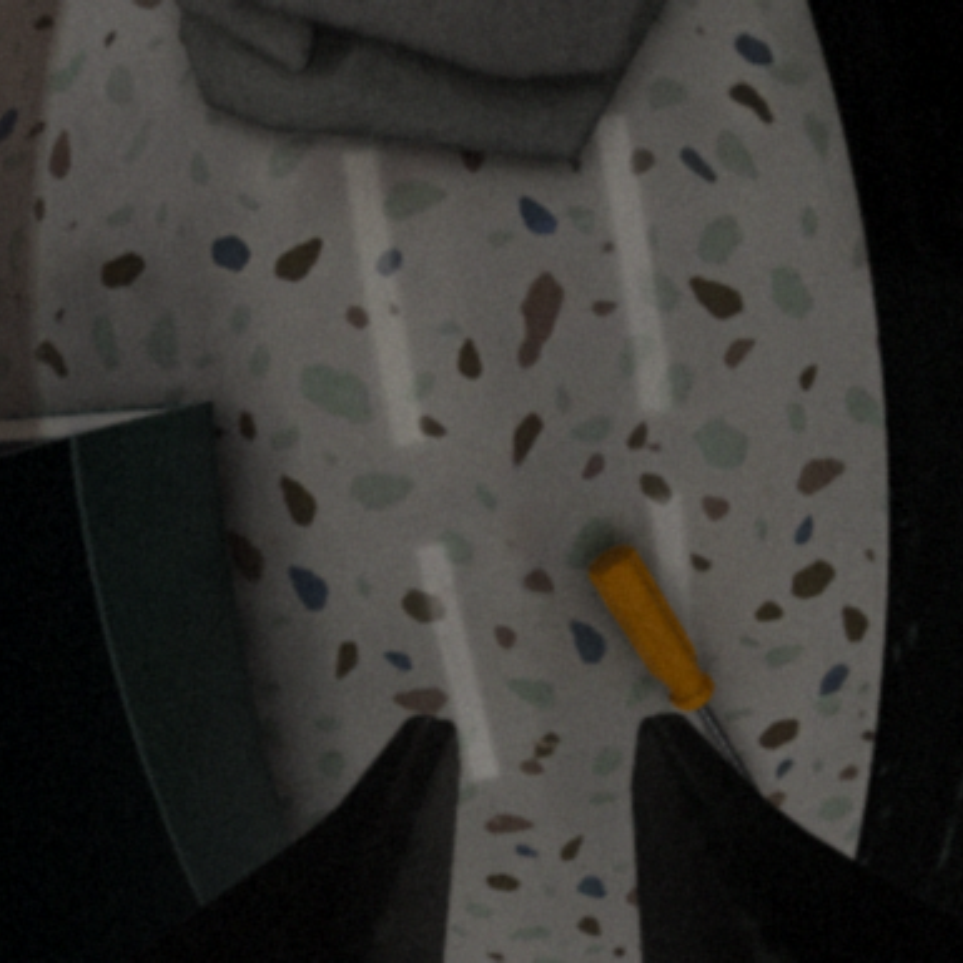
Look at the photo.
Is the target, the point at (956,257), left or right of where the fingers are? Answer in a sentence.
Relative to the end effector, the point at (956,257) falls on the right.
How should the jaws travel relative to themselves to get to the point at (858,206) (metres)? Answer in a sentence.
In the tool frame, the point at (858,206) is offset from the fingertips by 0.118 meters right, 0.136 meters up and 0.118 meters forward.
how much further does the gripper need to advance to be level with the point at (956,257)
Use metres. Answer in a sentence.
The approach-axis offset between the TCP and the point at (956,257) is 0.119 meters.
